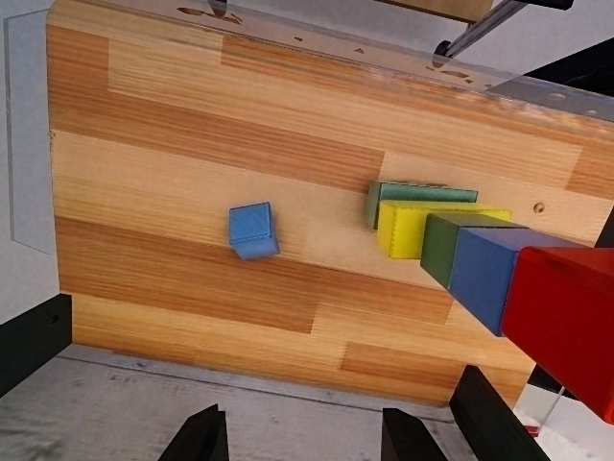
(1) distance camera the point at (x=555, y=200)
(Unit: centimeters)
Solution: 19.1 cm
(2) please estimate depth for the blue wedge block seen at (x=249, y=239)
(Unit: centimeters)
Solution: 17.7 cm
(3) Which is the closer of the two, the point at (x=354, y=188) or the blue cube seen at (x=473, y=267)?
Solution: the blue cube seen at (x=473, y=267)
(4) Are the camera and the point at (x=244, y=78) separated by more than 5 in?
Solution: yep
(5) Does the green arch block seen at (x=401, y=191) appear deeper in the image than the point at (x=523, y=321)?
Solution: yep
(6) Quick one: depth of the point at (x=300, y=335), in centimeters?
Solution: 21.7 cm
